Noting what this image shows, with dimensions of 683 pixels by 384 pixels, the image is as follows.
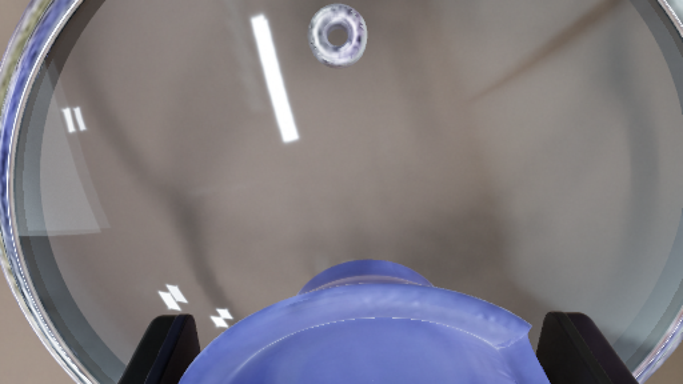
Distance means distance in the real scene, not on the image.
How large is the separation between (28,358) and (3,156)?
153 mm

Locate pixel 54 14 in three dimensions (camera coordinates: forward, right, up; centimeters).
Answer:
(8.1, -5.2, 3.2)

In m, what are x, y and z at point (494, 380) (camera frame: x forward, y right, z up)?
(0.073, 0.025, -0.030)

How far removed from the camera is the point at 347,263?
0.085 meters

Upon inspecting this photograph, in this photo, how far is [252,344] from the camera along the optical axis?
57mm

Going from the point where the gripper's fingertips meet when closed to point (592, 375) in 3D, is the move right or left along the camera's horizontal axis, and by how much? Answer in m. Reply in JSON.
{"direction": "right", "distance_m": 0.030}

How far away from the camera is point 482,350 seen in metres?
0.069

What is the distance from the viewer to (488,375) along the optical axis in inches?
2.87

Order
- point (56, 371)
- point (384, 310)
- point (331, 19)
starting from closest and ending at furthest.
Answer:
point (384, 310) < point (331, 19) < point (56, 371)

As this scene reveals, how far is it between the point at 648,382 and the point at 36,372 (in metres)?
0.278

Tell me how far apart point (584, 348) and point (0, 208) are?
4.57 inches

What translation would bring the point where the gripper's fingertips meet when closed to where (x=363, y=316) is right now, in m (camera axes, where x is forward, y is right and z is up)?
(-0.030, -0.002, 0.012)

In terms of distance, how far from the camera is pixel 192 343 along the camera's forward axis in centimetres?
7.7

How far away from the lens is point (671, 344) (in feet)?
0.378

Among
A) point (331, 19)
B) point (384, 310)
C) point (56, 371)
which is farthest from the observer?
point (56, 371)

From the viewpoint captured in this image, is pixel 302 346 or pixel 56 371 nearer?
pixel 302 346

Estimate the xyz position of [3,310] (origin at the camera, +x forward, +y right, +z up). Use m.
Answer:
(0.190, -0.142, -0.050)

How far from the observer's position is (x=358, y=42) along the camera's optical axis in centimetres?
7.5

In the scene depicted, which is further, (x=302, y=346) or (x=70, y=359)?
(x=70, y=359)

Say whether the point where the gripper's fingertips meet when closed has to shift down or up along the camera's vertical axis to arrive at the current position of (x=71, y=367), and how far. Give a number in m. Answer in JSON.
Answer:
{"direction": "down", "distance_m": 0.019}

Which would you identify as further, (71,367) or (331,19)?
(71,367)

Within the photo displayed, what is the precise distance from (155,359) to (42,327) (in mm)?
67

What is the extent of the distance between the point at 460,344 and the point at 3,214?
9.8 cm

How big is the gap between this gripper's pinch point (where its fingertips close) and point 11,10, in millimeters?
144

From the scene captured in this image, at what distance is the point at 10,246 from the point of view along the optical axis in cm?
10.2

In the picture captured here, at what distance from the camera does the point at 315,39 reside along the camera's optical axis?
0.075 meters

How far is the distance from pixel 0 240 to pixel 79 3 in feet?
0.195
